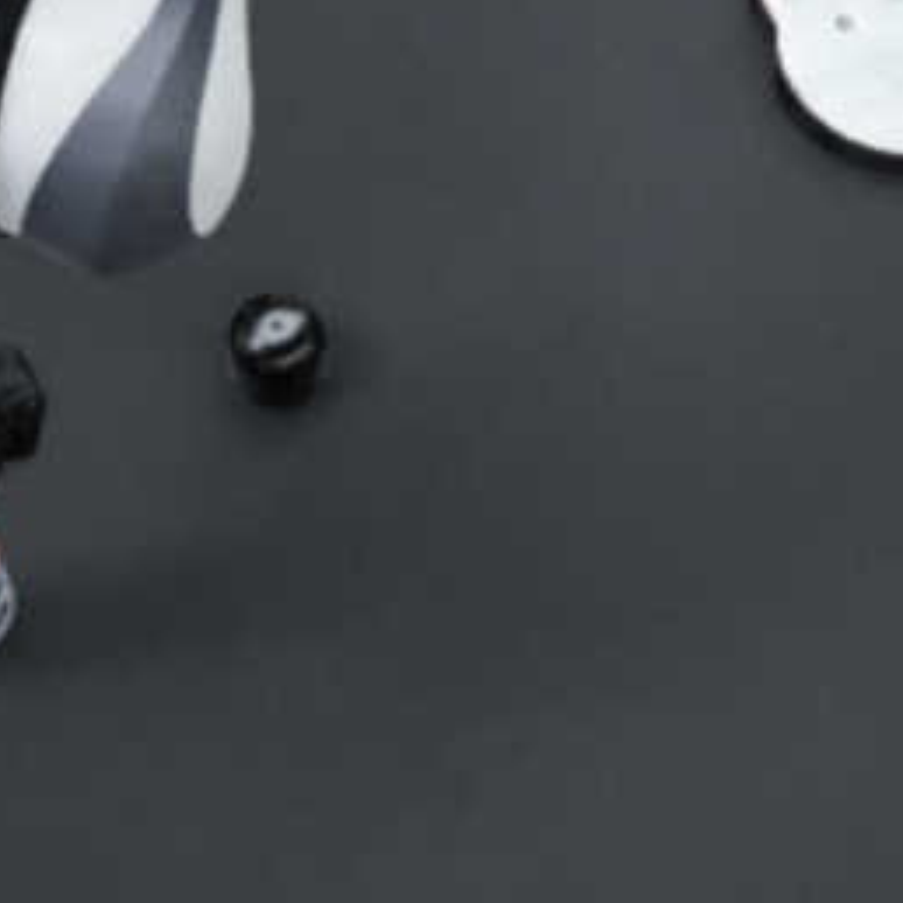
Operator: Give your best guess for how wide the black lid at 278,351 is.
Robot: About 0.05 m.
